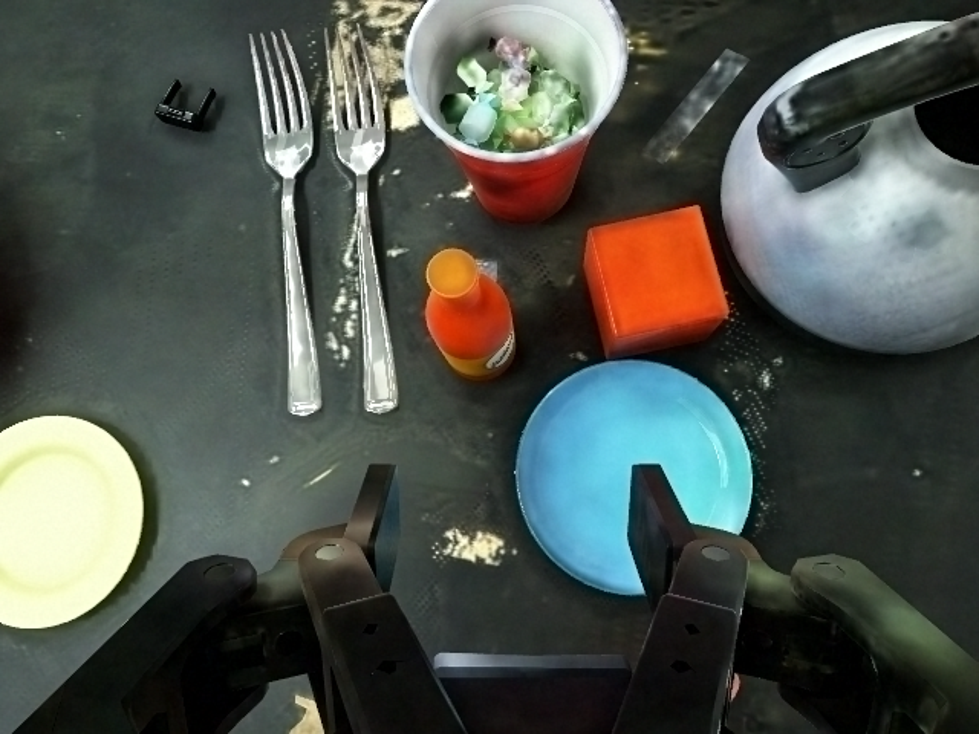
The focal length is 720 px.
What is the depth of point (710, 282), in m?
0.289
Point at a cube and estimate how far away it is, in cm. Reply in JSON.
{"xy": [638, 306], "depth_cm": 28.9}
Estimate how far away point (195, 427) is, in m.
0.343
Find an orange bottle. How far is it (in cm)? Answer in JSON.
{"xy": [491, 344], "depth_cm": 27.5}
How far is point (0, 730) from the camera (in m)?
0.324
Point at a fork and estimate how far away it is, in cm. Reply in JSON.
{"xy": [286, 150], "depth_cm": 36.4}
